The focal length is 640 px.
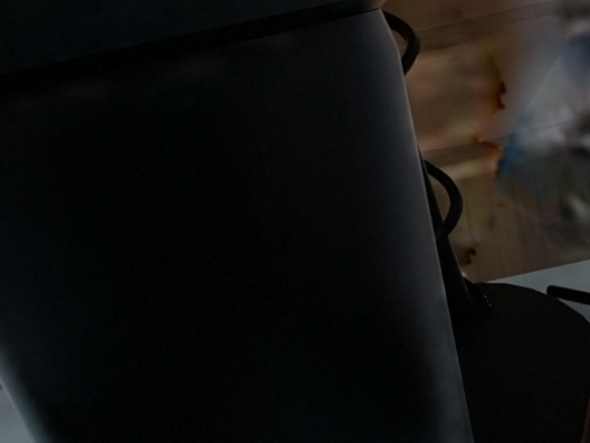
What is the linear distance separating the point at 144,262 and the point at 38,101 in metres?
0.02

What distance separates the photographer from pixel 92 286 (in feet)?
0.24

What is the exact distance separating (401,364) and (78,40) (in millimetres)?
56

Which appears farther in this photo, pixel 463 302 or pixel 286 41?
pixel 463 302

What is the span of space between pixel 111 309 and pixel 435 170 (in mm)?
196

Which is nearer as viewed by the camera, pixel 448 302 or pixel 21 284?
pixel 21 284

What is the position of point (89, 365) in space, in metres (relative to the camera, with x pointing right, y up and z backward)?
(-0.023, -0.016, -0.079)

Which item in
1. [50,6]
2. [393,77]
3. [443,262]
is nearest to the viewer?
[50,6]

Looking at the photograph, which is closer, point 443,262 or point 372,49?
point 372,49

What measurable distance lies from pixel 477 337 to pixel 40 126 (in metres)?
0.22

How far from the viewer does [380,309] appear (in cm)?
8.5

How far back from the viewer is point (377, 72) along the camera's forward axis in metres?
0.08

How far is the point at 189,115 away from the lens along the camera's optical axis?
68mm

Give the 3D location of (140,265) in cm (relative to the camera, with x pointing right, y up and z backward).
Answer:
(-1.6, -0.5, -7.3)

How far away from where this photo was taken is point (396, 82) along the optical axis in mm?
88

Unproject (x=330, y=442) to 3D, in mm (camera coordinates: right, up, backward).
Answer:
(5, -29, -84)

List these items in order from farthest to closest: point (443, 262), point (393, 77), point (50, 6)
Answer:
point (443, 262)
point (393, 77)
point (50, 6)

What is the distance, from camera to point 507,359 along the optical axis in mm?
238

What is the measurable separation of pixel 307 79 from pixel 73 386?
45mm

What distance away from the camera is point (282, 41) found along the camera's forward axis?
0.237 feet

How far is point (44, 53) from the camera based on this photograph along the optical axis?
6.5 centimetres

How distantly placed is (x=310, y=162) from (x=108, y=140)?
21 mm

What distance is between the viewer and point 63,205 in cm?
7.1
